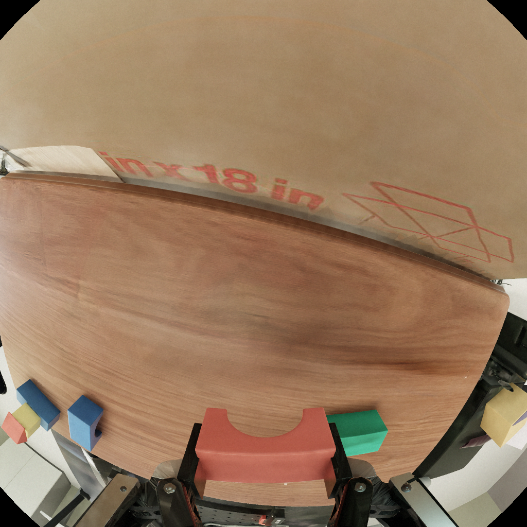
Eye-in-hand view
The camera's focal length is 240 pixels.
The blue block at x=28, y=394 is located 299 millimeters from the end effector's fingertips.
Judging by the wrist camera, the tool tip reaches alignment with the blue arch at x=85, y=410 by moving down.
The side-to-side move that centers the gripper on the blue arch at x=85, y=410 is 175 millimeters left.
